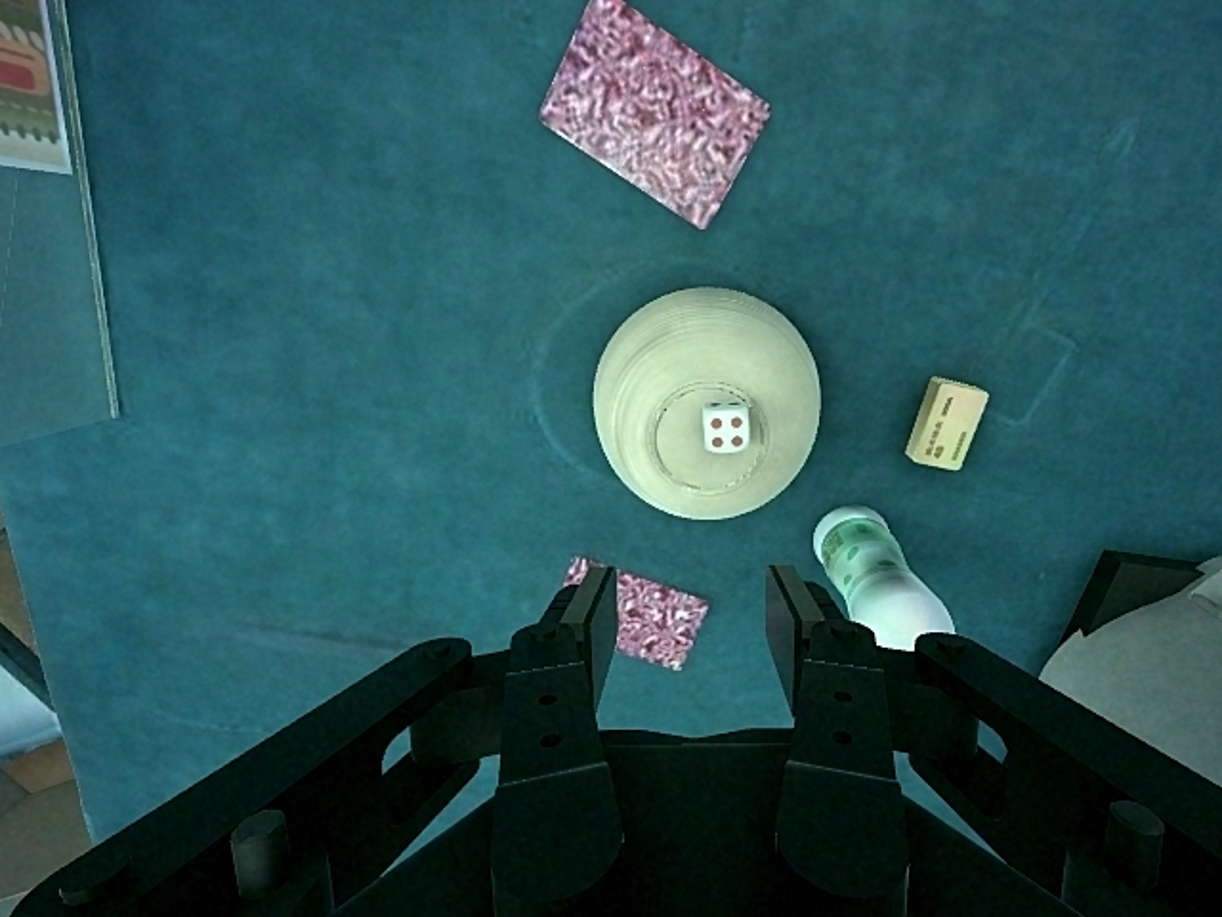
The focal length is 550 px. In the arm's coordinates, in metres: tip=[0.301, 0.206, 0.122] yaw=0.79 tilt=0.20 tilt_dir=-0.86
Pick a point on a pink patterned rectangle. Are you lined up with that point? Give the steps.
Pink patterned rectangle: at (671, 142)
Spot straight below the gripper: (692, 473)
Gap right in the image: about -0.009 m
Gap up in the image: about 0.134 m
Image right, in the arm's axes = (cos(yaw), sin(yaw)) = (cos(0.79), sin(0.79)) = (0.704, 0.710)
Image up, in the arm's axes = (-sin(yaw), cos(yaw)) = (-0.710, 0.704)
Move = gap right * image right + gap up * image up = -0.009 * (0.704, 0.710) + 0.134 * (-0.710, 0.704) = (-0.101, 0.088) m
Goal = tip + move = (0.301, 0.206) + (-0.101, 0.088) = (0.200, 0.294) m
Distance to move = sqrt((-0.101)^2 + 0.088^2) = 0.134 m
Lined up (within 0.02 m)? 0.134 >= 0.02, so no
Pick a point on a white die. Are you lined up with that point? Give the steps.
White die: at (726, 432)
Spot straight below the gripper: (692, 473)
Gap right in the image: about 0.014 m
Gap up in the image: about 0.025 m
Image right, in the arm's axes = (cos(yaw), sin(yaw)) = (cos(0.79), sin(0.79)) = (0.704, 0.710)
Image up, in the arm's axes = (-sin(yaw), cos(yaw)) = (-0.710, 0.704)
Move = gap right * image right + gap up * image up = 0.014 * (0.704, 0.710) + 0.025 * (-0.710, 0.704) = (-0.008, 0.028) m
Goal = tip + move = (0.301, 0.206) + (-0.008, 0.028) = (0.293, 0.234) m
Distance to move = sqrt((-0.008)^2 + 0.028^2) = 0.029 m
Lined up (within 0.02 m)? 0.029 >= 0.02, so no
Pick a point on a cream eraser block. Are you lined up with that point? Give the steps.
Cream eraser block: at (944, 440)
Spot straight below the gripper: (692, 473)
Gap right in the image: about 0.125 m
Gap up in the image: about 0.000 m
Image right, in the arm's axes = (cos(yaw), sin(yaw)) = (cos(0.79), sin(0.79)) = (0.704, 0.710)
Image up, in the arm's axes = (-sin(yaw), cos(yaw)) = (-0.710, 0.704)
Move = gap right * image right + gap up * image up = 0.125 * (0.704, 0.710) + 0.000 * (-0.710, 0.704) = (0.088, 0.089) m
Goal = tip + move = (0.301, 0.206) + (0.088, 0.089) = (0.389, 0.295) m
Distance to move = sqrt(0.088^2 + 0.089^2) = 0.125 m
Lined up (within 0.02 m)? 0.125 >= 0.02, so no
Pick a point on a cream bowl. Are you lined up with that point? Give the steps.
Cream bowl: at (743, 354)
Spot straight below the gripper: (692, 473)
Gap right in the image: about 0.021 m
Gap up in the image: about 0.049 m
Image right, in the arm's axes = (cos(yaw), sin(yaw)) = (cos(0.79), sin(0.79)) = (0.704, 0.710)
Image up, in the arm's axes = (-sin(yaw), cos(yaw)) = (-0.710, 0.704)
Move = gap right * image right + gap up * image up = 0.021 * (0.704, 0.710) + 0.049 * (-0.710, 0.704) = (-0.020, 0.049) m
Goal = tip + move = (0.301, 0.206) + (-0.020, 0.049) = (0.281, 0.255) m
Distance to move = sqrt((-0.020)^2 + 0.049^2) = 0.053 m
Lined up (within 0.02 m)? 0.053 >= 0.02, so no
